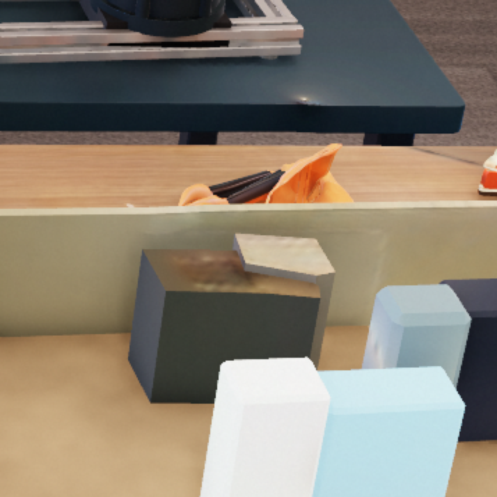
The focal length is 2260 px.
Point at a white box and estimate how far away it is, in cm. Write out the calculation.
Position in the image: (258, 435)
Opposite edges: (209, 442), (318, 459)
Apparent size = √((318 − 209)² + (459 − 442)²) = 110 px
True size ≈ 4.6 cm
Depth = focal length × true size ÷ apparent size = 2260 × 4.6 ÷ 110 = 94.5 cm
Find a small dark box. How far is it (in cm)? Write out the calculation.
Position in the image: (174, 326)
Opposite edges: (133, 318), (327, 318)
Apparent size = 327 − 133 = 194 px
True size ≈ 8.6 cm
Depth = focal length × true size ÷ apparent size = 2260 × 8.6 ÷ 194 = 100.2 cm
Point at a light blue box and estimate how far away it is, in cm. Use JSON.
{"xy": [375, 454], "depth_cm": 92.0}
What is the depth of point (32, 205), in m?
1.315
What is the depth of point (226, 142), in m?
3.073
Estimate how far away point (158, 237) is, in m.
1.012
